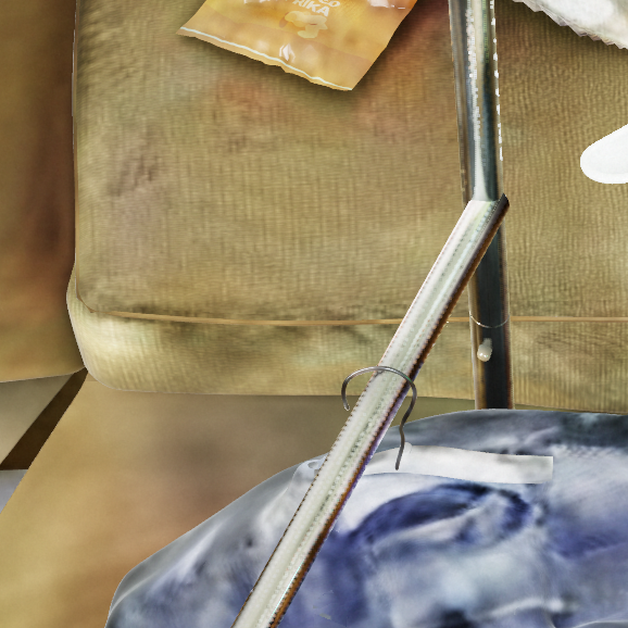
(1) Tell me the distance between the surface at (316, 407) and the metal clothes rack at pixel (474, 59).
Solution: 0.77 m
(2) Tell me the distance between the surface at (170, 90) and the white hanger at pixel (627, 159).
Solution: 0.44 m
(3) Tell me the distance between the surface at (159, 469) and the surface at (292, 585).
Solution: 0.79 m
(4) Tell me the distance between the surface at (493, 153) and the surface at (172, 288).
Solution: 0.57 m
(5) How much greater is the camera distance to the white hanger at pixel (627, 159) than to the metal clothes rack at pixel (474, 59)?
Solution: 0.36 m
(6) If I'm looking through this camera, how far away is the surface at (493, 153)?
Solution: 2.22 m
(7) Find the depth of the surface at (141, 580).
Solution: 2.40 m
